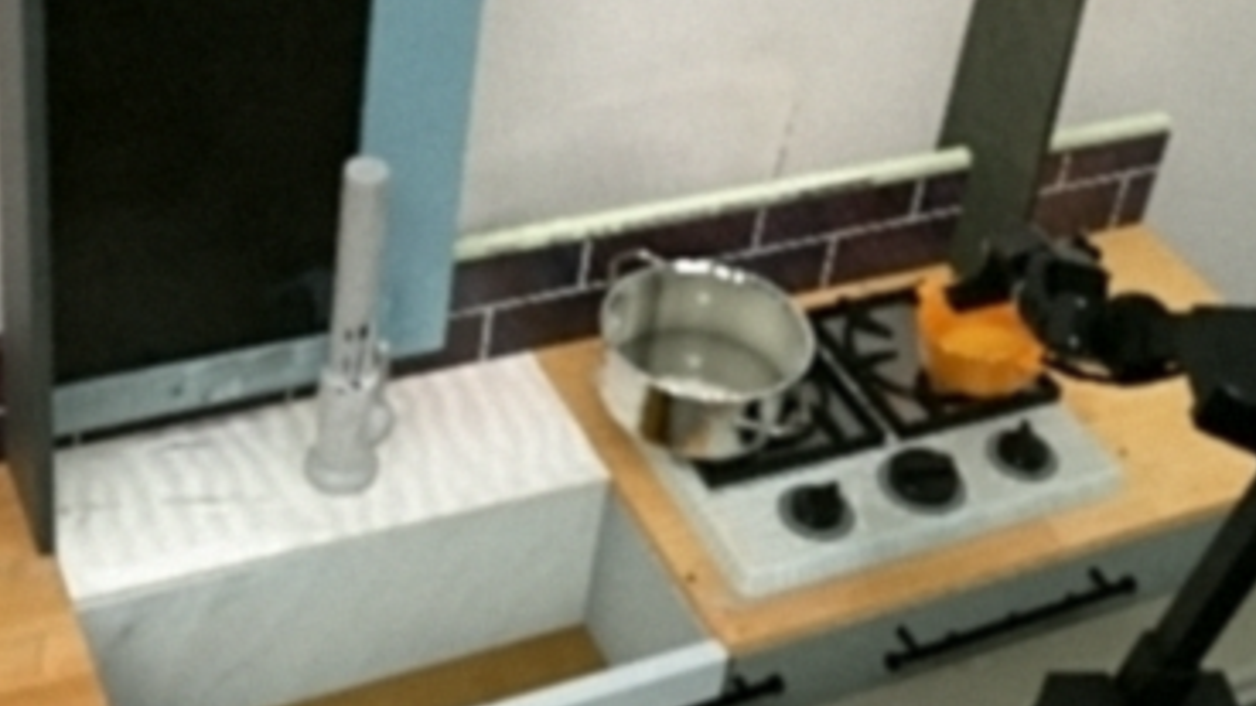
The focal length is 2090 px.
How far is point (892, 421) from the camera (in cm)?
143.6
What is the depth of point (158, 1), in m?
1.16
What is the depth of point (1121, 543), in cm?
142.6
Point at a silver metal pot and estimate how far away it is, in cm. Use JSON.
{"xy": [728, 356], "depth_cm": 144.4}
